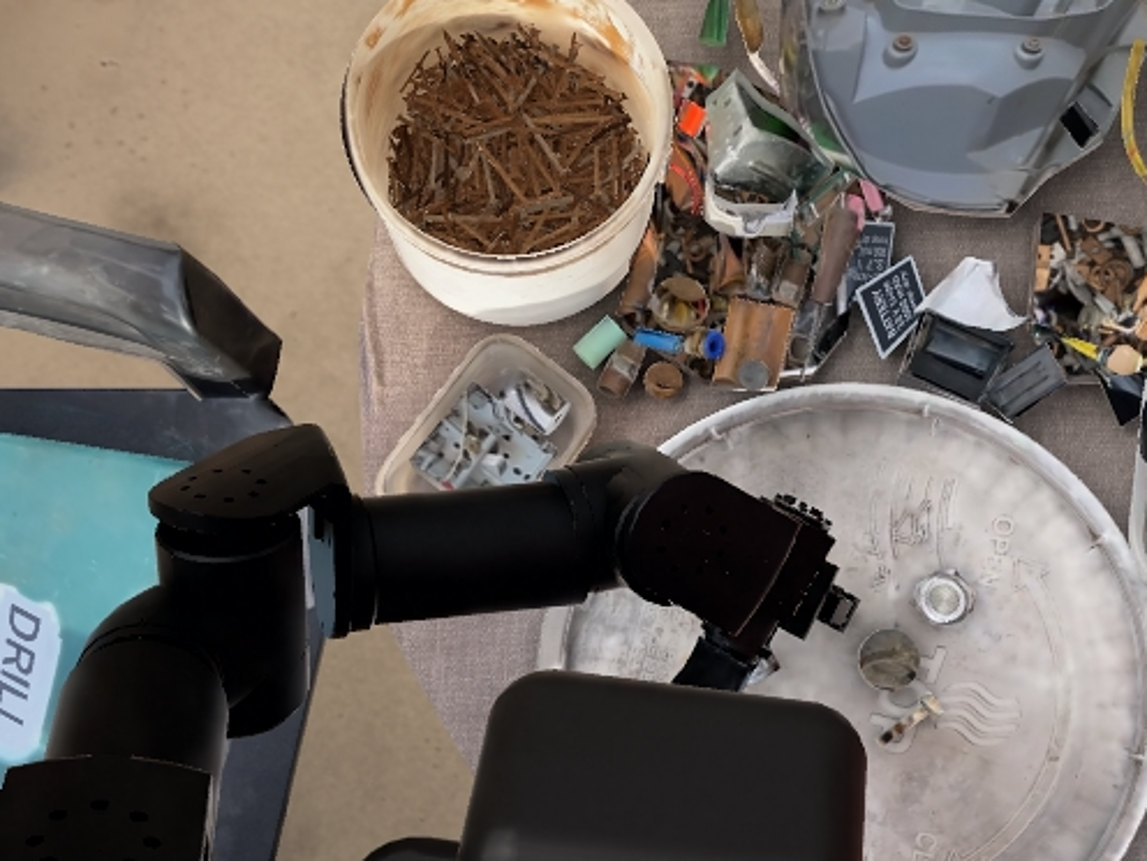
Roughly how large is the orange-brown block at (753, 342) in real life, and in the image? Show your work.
True span ≈ 6.6 cm
Endpoints: (742, 390), (763, 303)
Span in pixels = √((763 - 742)² + (390 - 303)²) = 89 px
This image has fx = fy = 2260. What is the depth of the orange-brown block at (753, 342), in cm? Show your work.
Distance = focal length × true span / span in pixels = 2260 × 6.6 / 89 = 167.6 cm
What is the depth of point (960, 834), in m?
1.58
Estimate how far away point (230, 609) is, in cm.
118.3
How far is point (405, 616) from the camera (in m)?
1.29
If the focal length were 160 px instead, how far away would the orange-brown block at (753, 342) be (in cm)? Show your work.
Distance = focal length × true span / span in pixels = 160 × 6.6 / 89 = 11.9 cm
